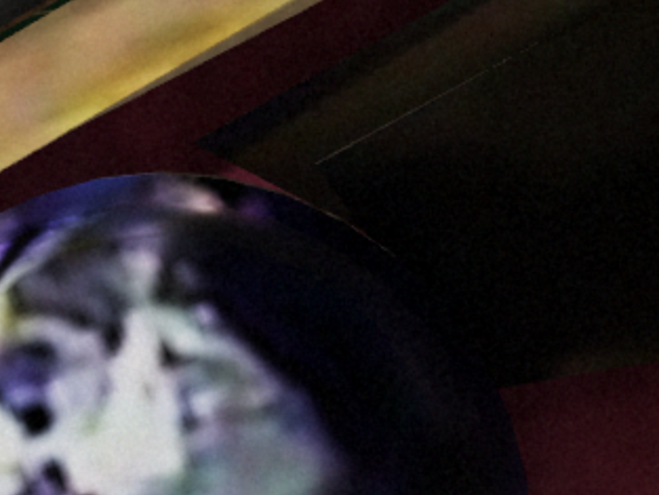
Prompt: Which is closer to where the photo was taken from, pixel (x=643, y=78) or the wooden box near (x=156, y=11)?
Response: The wooden box near (x=156, y=11)

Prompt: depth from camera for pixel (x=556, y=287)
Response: 12.9 cm

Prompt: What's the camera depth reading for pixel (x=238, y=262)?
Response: 12.1 cm

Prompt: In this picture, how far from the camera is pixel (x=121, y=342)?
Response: 12.1 cm

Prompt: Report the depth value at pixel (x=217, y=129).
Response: 13.5 cm

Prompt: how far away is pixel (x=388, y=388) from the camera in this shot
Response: 12.3 cm

